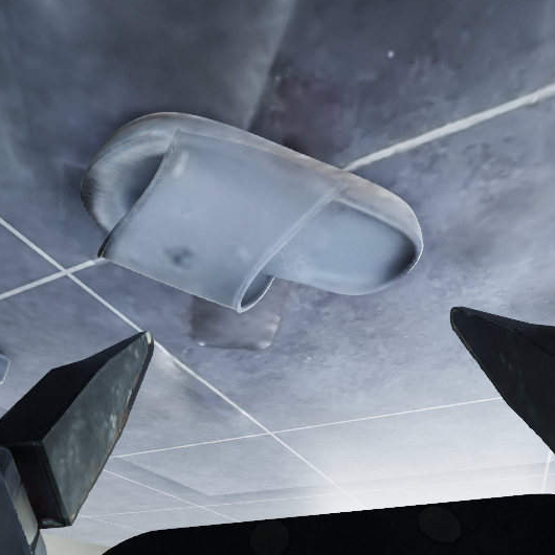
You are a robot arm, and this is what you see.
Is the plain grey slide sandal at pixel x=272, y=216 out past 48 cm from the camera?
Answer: No
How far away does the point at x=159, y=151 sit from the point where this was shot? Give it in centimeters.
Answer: 22.9
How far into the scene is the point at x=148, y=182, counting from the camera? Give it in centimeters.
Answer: 24.6
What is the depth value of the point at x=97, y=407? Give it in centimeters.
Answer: 8.7
